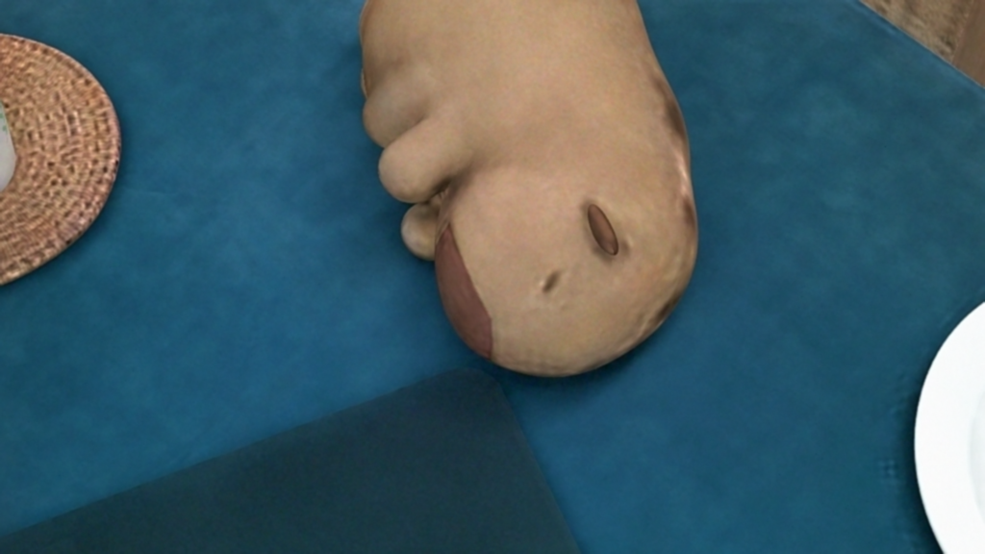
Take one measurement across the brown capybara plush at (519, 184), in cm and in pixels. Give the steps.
Real size ≈ 13.0 cm
Edges: (389, 193), (690, 173)
Apparent size = √((690 − 389)² + (193 − 173)²) = 302 px
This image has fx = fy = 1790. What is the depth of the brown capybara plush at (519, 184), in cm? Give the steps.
Distance from the camera = focal length × real size ÷ apparent size = 1790 × 13.0 ÷ 302 = 77.1 cm
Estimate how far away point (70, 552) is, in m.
0.767
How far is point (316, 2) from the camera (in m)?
0.930
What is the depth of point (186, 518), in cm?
77.5
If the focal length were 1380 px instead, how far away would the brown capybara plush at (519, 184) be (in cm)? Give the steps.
Distance from the camera = focal length × real size ÷ apparent size = 1380 × 13.0 ÷ 302 = 59.4 cm
